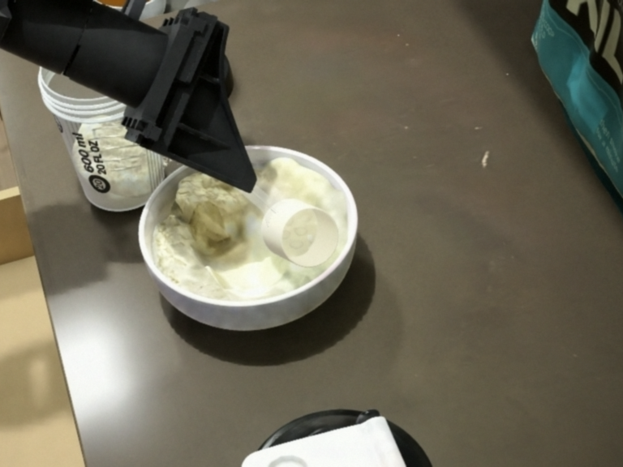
(1) Tell me how far into the scene the white bowl @ column 335, row 273 sits, measured from the camera.
(1) 266 cm
(2) 80 cm
(3) 146 cm
(4) 44 cm
Solution: (2) 80 cm
(2) Quick one: depth of the measuring scoop @ column 301, row 224?
(1) 114 cm
(2) 79 cm
(3) 55 cm
Solution: (2) 79 cm
(3) Estimate the true distance between pixel column 80, row 263 and the measuring scoop @ column 301, row 224.
(1) 5 cm
(2) 11 cm
(3) 44 cm
(4) 22 cm
Solution: (4) 22 cm
(4) Is pixel column 80, row 263 farther from the camera than pixel column 229, row 54, or is it the other way around?
(1) pixel column 80, row 263
(2) pixel column 229, row 54
Solution: (2) pixel column 229, row 54
(5) If I drew a straight line from pixel column 461, row 68 to the white bowl @ column 335, row 273, how long would it be?
(1) 33 cm
(2) 62 cm
(3) 118 cm
Solution: (1) 33 cm
(6) Pixel column 29, row 222 to pixel column 229, row 54, how far?
(1) 27 cm
(2) 12 cm
Solution: (1) 27 cm
(7) What's the distance to pixel column 574, row 87 from the camera position?
(1) 57 cm
(2) 93 cm
(3) 152 cm
(4) 247 cm
Solution: (2) 93 cm
(8) Length of the straight line joining pixel column 574, row 87 and pixel column 165, row 173?
(1) 16 cm
(2) 169 cm
(3) 36 cm
(4) 78 cm
Solution: (3) 36 cm
